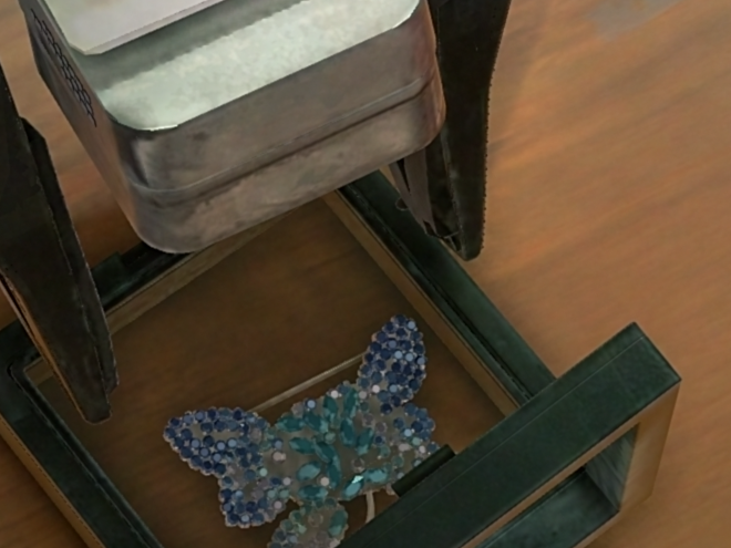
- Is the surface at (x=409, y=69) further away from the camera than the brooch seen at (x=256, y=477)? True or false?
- False.
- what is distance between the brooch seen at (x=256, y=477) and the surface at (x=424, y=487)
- 7.3 centimeters.
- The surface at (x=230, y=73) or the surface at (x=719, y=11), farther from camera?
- The surface at (x=719, y=11).
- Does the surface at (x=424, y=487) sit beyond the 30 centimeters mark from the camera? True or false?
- True.
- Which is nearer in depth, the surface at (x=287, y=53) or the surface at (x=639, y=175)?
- The surface at (x=287, y=53).
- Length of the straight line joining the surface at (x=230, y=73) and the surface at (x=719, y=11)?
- 18.0 centimeters.
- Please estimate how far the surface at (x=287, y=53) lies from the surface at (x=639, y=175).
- 16.0 centimeters.
